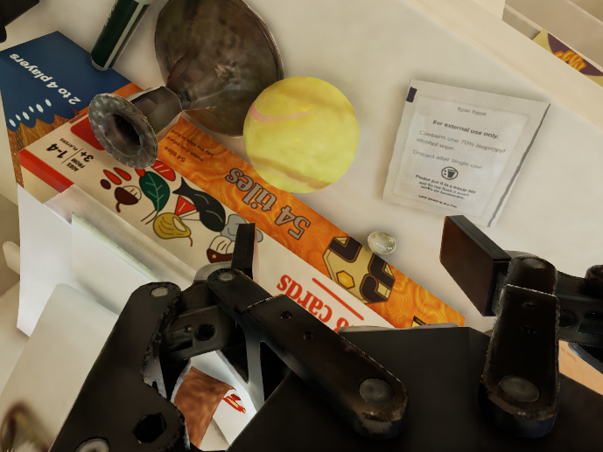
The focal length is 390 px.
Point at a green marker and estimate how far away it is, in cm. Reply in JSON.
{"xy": [128, 14], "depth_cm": 24.0}
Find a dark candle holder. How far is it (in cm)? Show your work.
Pixel: (194, 57)
Edge pixels: (130, 167), (251, 7)
Size in the image = sqrt((251 - 130)**2 + (167 - 7)**2) = 201 px
Physical size ~ 11.1 cm
Depth = focal length * physical size / size in the image = 390 * 11.1 / 201 = 21.5 cm
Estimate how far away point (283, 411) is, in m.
0.076
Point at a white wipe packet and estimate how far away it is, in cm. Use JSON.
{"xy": [438, 130], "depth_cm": 21.1}
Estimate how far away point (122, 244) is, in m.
0.216
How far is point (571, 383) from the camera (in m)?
0.079
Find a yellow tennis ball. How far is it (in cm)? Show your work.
Pixel: (303, 149)
Edge pixels: (272, 84), (330, 184)
Size in the image = sqrt((330 - 272)**2 + (184 - 84)**2) = 116 px
Physical size ~ 5.9 cm
Depth = focal length * physical size / size in the image = 390 * 5.9 / 116 = 19.8 cm
